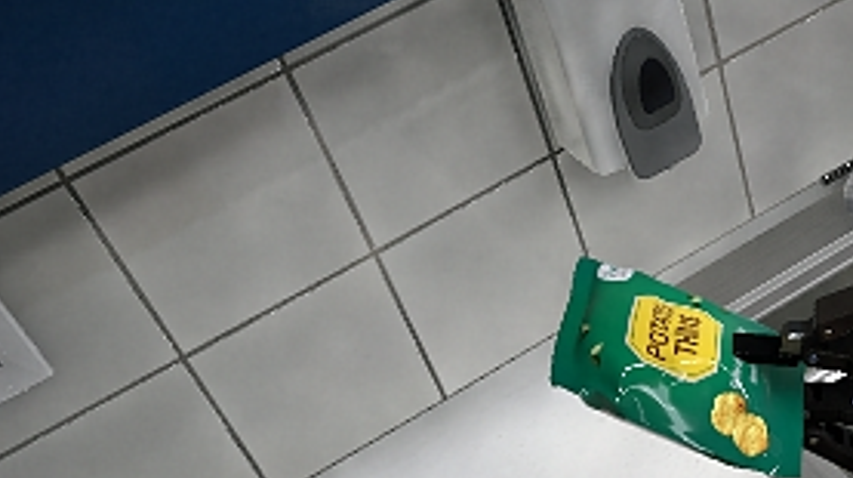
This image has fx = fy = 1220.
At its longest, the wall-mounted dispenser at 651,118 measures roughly 14 centimeters.
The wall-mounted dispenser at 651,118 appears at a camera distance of 111 centimeters.
